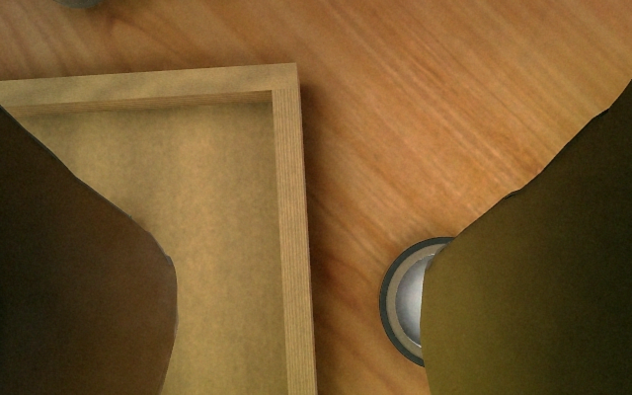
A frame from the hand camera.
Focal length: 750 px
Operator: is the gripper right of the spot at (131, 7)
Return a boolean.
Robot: True
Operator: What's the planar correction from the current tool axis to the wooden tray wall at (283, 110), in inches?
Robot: Left by 0.3 in, down by 1.5 in
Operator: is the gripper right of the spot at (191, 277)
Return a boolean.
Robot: True
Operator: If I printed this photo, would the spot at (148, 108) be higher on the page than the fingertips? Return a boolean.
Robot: True
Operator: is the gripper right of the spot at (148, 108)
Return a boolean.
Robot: True
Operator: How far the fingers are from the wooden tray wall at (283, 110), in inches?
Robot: About 5.8 in
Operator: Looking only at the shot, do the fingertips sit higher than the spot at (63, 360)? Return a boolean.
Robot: True
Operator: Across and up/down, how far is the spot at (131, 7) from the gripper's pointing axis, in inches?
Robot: Left by 2.4 in, down by 0.7 in
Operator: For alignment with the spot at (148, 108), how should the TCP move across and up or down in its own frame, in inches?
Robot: Left by 2.1 in, down by 1.7 in
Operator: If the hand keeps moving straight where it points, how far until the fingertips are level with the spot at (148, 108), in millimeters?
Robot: About 158 mm
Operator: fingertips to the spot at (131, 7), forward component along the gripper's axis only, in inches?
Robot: About 7.3 in
